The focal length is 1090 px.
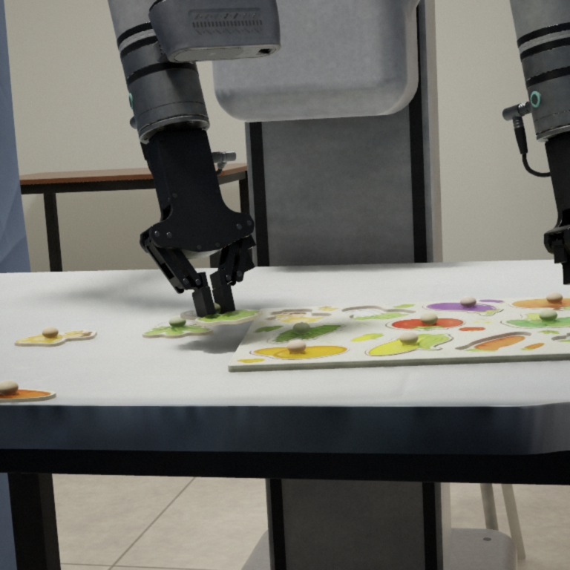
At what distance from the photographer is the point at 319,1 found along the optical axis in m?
1.102

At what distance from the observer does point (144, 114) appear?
83.3cm

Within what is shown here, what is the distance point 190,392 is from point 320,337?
15.6 centimetres

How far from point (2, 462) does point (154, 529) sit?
178.0cm

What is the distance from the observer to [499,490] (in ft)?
8.634

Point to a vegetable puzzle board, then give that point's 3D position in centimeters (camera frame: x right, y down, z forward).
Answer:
(500,341), at (15.6, 4.1, 78.8)

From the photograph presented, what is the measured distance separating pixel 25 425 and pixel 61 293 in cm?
47.5

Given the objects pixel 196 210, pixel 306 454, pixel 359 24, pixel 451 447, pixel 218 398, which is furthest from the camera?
pixel 359 24

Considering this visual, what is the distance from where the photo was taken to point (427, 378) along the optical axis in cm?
70.0

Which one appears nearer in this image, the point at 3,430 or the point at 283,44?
the point at 3,430

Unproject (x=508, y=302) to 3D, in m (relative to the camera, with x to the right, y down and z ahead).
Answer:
(0.190, 0.015, 0.926)

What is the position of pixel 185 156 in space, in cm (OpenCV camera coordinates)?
(-7.7, -9.9, 83.8)

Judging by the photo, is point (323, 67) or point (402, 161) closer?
point (323, 67)

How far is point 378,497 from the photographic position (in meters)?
1.364

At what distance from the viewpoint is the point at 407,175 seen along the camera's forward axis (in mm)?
1292

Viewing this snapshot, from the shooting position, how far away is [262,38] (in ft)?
2.593

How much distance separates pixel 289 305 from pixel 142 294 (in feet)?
0.624

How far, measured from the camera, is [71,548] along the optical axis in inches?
95.26
